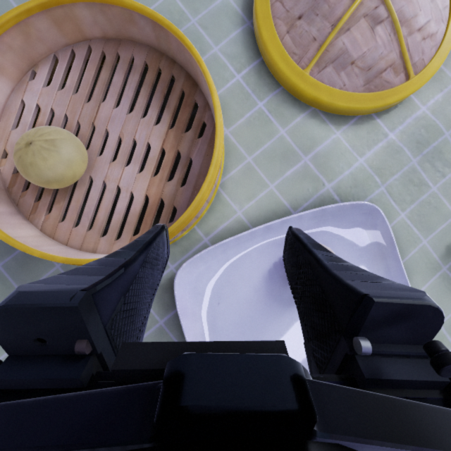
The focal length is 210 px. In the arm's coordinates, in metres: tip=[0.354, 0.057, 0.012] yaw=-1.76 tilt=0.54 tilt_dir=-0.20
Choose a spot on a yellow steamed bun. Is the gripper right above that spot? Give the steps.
Yellow steamed bun: at (39, 158)
Spot straight below the gripper: (223, 232)
Gap right in the image ≈ -0.147 m
Gap up in the image ≈ 0.055 m
Image right, in the arm's axes = (cos(yaw), sin(yaw)) = (cos(-1.76), sin(-1.76)) = (-0.188, -0.982)
Image up, in the arm's axes = (-sin(yaw), cos(yaw)) = (0.982, -0.188)
Move = gap right × image right + gap up × image up = -0.147 × (-0.188, -0.982) + 0.055 × (0.982, -0.188) = (0.082, 0.134) m
New position = tip + move = (0.354, 0.057) + (0.082, 0.134) = (0.436, 0.191) m
Length of the move = √(0.082² + 0.134²) = 0.157 m
Lined up (within 0.02 m)? 0.157 ≥ 0.02, so no
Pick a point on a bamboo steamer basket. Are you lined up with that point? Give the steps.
Bamboo steamer basket: at (77, 39)
Spot straight below the gripper: (223, 232)
Gap right in the image ≈ -0.145 m
Gap up in the image ≈ 0.180 m
Image right, in the arm's axes = (cos(yaw), sin(yaw)) = (cos(-1.76), sin(-1.76)) = (-0.188, -0.982)
Image up, in the arm's axes = (-sin(yaw), cos(yaw)) = (0.982, -0.188)
Move = gap right × image right + gap up × image up = -0.145 × (-0.188, -0.982) + 0.180 × (0.982, -0.188) = (0.204, 0.109) m
New position = tip + move = (0.354, 0.057) + (0.204, 0.109) = (0.558, 0.166) m
Length of the move = √(0.204² + 0.109²) = 0.231 m
Lined up (within 0.02 m)? 0.231 ≥ 0.02, so no
